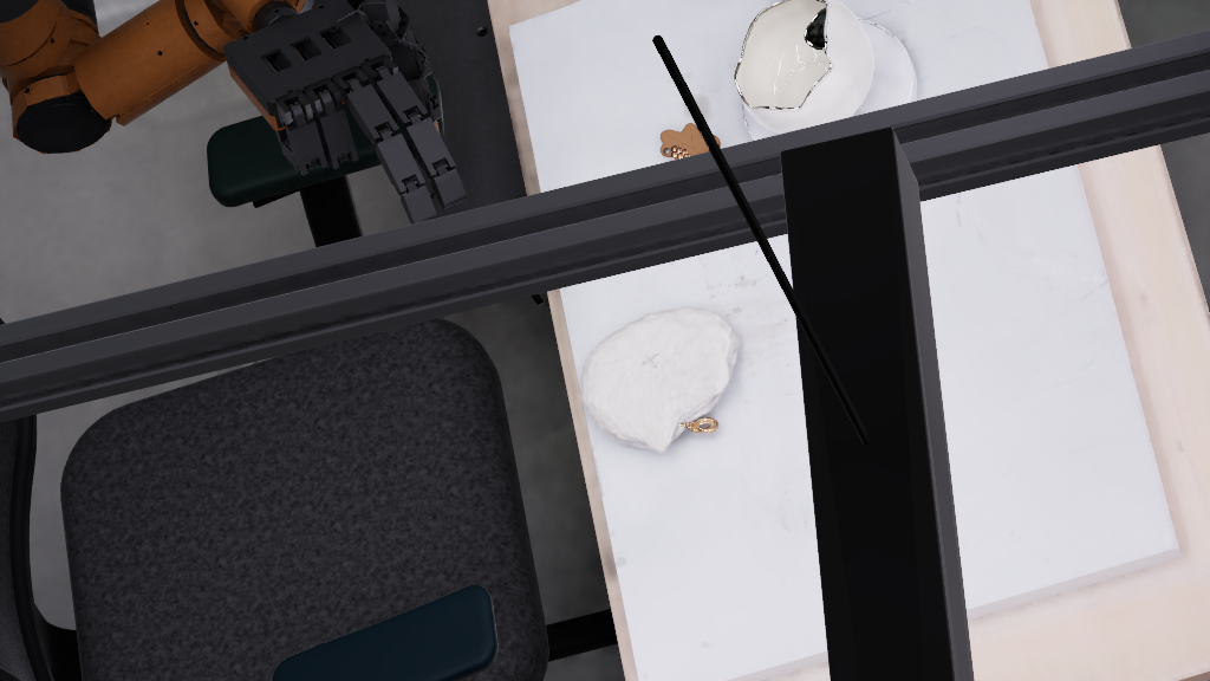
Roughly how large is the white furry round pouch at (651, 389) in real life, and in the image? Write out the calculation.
True size ≈ 14.1 cm
Endpoints: (636, 447), (674, 308)
Apparent size = √((674 − 636)² + (447 − 308)²) = 144 px
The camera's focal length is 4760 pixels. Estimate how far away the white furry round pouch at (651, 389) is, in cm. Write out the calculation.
Distance from the camera = focal length × true size / apparent size = 4760 × 14.1 / 144 = 466.1 cm
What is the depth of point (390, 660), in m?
4.337
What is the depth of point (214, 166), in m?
4.660
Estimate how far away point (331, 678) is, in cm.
435.3
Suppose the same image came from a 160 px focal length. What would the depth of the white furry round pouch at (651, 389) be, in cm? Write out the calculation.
Distance from the camera = focal length × true size / apparent size = 160 × 14.1 / 144 = 15.7 cm
